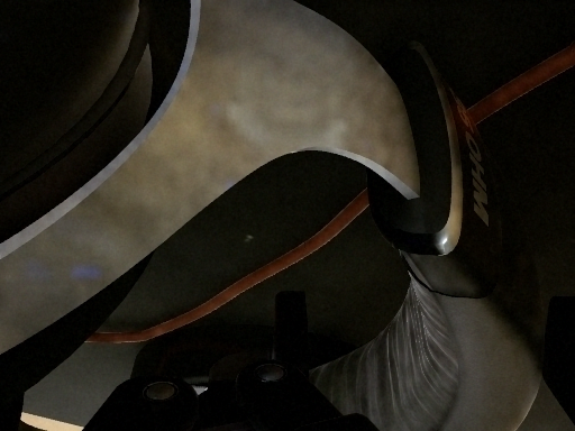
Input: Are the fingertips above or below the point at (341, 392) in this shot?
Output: In the shot, the fingertips are above the point at (341, 392).
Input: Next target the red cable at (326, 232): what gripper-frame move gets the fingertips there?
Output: 2.3cm to the left, 1.6cm up and 2.2cm forward.
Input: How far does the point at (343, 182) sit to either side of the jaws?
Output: 1.9cm to the left, more or less.
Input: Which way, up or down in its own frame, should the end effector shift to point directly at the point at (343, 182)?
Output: The gripper should go up.
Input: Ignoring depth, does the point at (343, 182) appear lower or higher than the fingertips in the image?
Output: In the image, the point at (343, 182) appears higher than the fingertips.
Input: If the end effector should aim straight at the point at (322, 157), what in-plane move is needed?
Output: Adjust 2.5cm to the left and 4.0cm up.
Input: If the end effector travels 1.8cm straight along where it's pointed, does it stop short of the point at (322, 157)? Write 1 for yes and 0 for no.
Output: 0
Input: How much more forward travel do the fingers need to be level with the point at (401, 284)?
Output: 3.9cm forward.
